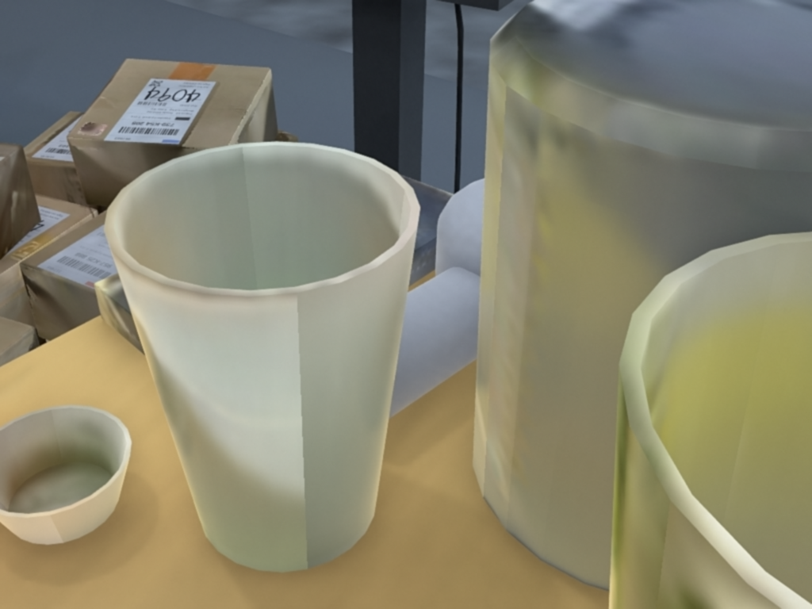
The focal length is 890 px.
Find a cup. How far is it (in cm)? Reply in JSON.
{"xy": [266, 416], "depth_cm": 20.1}
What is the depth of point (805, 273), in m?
0.165
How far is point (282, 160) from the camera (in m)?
0.237
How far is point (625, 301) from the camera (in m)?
0.186
